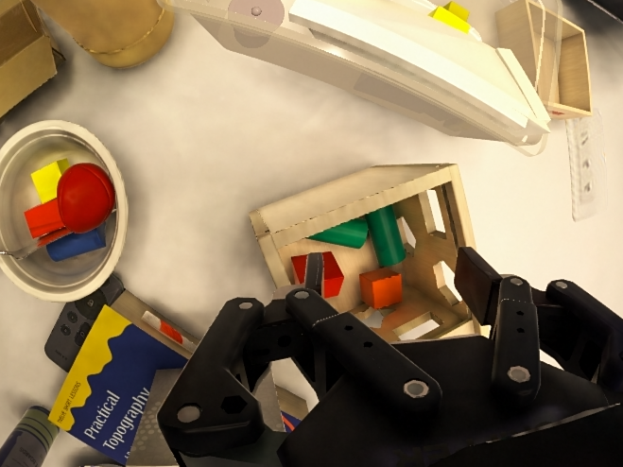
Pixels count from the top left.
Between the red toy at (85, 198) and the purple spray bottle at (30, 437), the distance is 11.5 inches.
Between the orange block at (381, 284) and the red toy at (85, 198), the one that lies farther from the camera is the orange block.
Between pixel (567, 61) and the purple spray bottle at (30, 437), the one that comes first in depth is the purple spray bottle at (30, 437).
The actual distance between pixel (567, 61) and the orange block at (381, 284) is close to 16.3 inches.
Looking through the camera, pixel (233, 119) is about 12.5 inches away.
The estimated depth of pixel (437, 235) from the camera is 10.5 inches.
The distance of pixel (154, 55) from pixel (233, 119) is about 4.1 inches.
